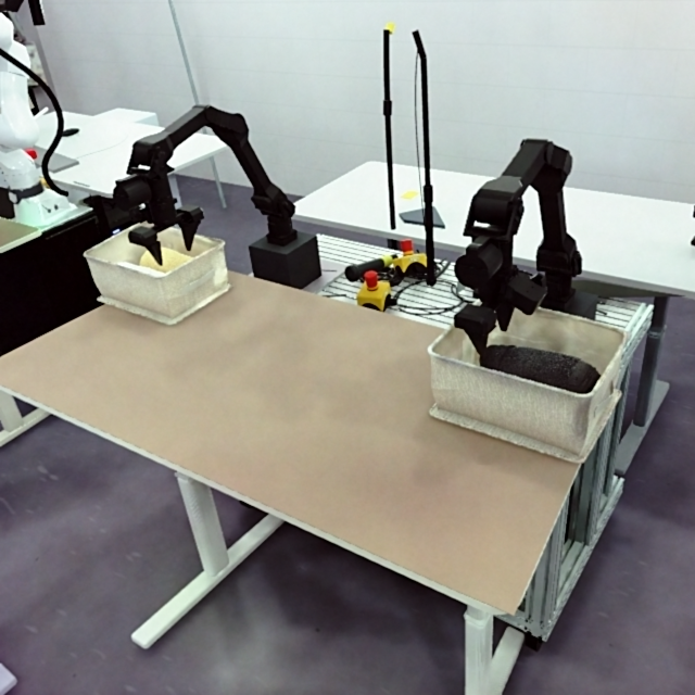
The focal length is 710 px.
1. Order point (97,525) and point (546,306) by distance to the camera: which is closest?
I'd say point (546,306).
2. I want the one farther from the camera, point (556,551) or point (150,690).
That would be point (150,690).
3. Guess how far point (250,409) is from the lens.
Point (250,409) sits about 1.35 m away.
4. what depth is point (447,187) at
The depth is 2.67 m.
